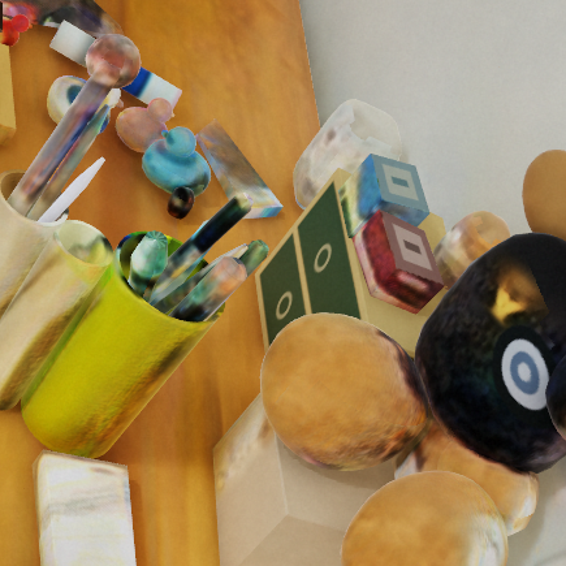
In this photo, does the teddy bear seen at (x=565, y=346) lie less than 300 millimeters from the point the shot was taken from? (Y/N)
N
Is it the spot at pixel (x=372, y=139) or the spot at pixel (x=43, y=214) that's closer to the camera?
The spot at pixel (x=43, y=214)
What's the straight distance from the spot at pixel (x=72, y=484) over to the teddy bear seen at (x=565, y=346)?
Around 273 millimeters
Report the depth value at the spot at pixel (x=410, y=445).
Around 778 millimeters
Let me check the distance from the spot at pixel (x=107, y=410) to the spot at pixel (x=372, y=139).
Around 376 millimeters
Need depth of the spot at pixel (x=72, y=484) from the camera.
Around 728 millimeters
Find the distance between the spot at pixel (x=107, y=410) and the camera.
Around 736 millimeters
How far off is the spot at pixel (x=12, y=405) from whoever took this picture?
Around 761 millimeters
